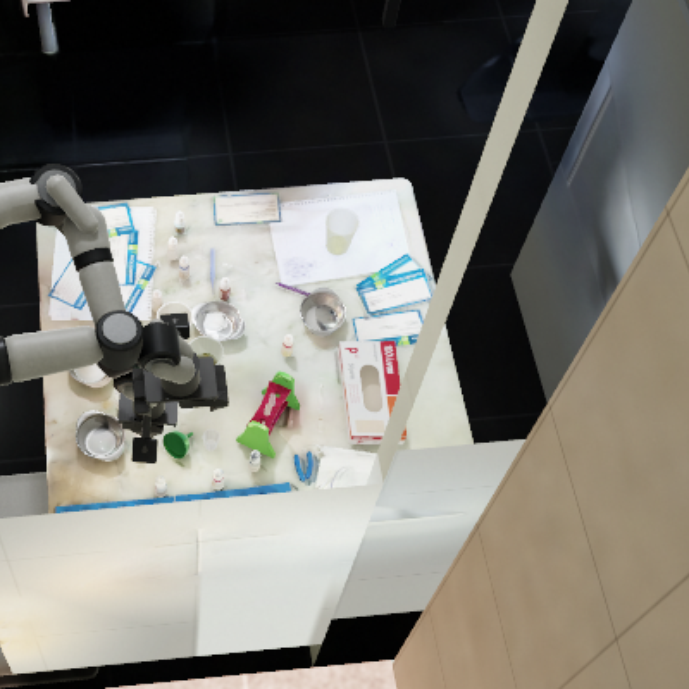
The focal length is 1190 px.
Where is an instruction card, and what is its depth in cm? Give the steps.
Position in the image: (238, 214)
Edge pixels: (213, 210), (280, 207)
Apparent size = sqrt((280 - 213)^2 + (210 - 207)^2) = 67 px
Actual size: about 14.0 cm
Distance = focal length * actual size / apparent size = 1190 * 14.0 / 67 = 248.7 cm
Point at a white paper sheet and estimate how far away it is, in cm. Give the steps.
Position in the image: (364, 252)
Edge pixels: (274, 246), (402, 224)
Apparent size = sqrt((402 - 274)^2 + (246 - 224)^2) = 130 px
Actual size: about 27.6 cm
Distance = focal length * actual size / apparent size = 1190 * 27.6 / 130 = 252.6 cm
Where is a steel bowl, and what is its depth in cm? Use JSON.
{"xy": [231, 328], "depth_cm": 234.9}
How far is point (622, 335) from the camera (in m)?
1.378
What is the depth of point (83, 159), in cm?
357.7
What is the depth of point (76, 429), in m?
2.208
